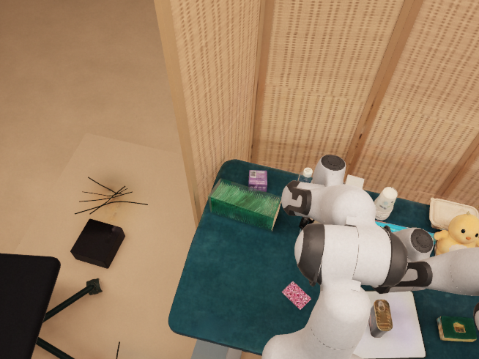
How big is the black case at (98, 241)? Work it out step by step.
Physical size ≈ 22.2 cm
Opposite edges: (87, 263), (108, 223)
Size in the image = √((108 - 87)² + (263 - 223)²) = 45 px
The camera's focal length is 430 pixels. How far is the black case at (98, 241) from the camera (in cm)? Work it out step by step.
Depth = focal length · physical size / size in the image = 430 · 22.2 / 45 = 212.1 cm
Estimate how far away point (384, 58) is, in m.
1.635
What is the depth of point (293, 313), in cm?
141.8
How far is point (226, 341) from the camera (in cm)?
135.1
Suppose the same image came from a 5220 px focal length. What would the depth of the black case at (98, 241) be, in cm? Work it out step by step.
Depth = focal length · physical size / size in the image = 5220 · 22.2 / 45 = 2575.2 cm
